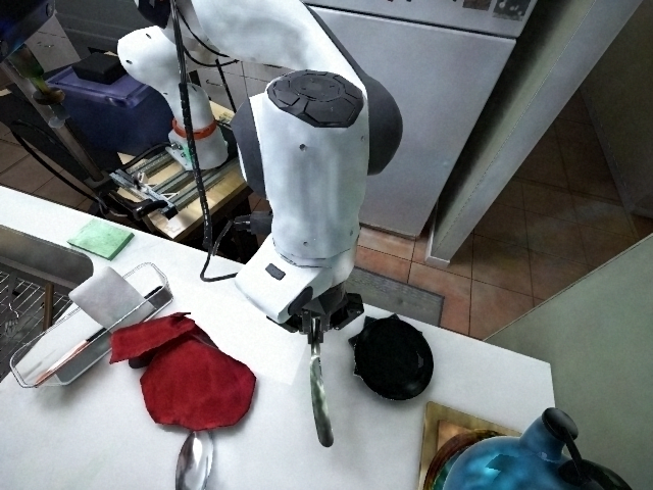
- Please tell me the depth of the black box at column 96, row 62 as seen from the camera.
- 35.5 in
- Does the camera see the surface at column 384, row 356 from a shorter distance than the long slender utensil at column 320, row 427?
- no
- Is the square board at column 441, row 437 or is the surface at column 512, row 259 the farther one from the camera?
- the surface at column 512, row 259
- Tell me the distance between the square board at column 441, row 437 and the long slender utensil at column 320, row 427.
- 7.1 in
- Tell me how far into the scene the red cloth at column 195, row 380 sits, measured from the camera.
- 17.3 in
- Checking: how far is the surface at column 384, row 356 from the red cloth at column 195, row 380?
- 11.9 in
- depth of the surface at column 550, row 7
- 39.8 in
